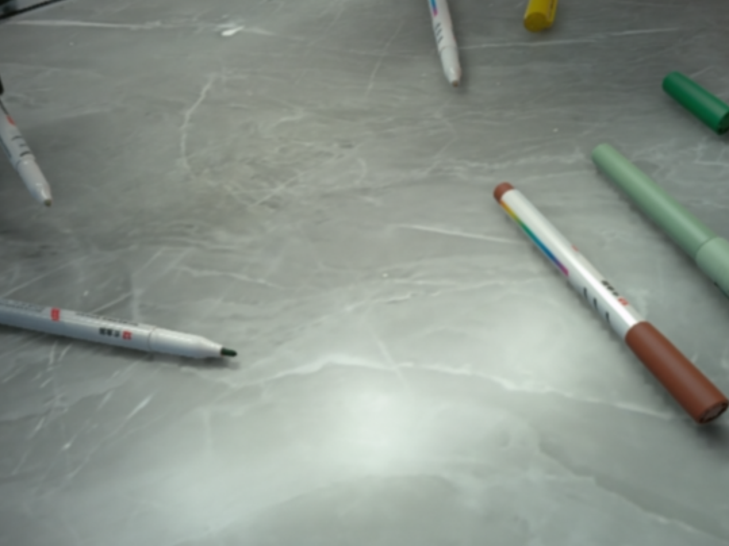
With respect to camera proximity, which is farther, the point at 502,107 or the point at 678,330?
the point at 502,107

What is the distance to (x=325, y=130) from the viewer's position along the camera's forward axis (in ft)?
1.480

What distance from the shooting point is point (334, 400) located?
0.320 m

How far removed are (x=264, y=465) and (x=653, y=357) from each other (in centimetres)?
13.2

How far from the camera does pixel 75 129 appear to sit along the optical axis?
1.629 ft

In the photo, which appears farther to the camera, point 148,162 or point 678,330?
point 148,162

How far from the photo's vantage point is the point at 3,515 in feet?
1.015

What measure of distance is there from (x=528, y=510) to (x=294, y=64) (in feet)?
1.020

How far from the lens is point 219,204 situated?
16.55 inches

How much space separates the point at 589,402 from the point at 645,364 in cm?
2.2

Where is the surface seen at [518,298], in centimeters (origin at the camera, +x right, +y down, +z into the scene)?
(5.8, 0.9, 34.1)

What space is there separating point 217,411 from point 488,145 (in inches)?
7.01

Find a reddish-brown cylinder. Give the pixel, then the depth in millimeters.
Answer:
[694, 403], 276 millimeters

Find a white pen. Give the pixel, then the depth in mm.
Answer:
(22, 168), 406 mm

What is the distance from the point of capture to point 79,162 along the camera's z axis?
1.542ft

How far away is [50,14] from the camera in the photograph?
2.035 ft

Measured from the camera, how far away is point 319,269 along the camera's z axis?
37.4cm

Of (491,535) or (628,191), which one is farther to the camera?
(628,191)

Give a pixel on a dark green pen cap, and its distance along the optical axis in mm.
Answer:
[693, 91], 401 mm

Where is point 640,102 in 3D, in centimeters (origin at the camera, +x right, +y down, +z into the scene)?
(12.7, -7.9, 42.1)
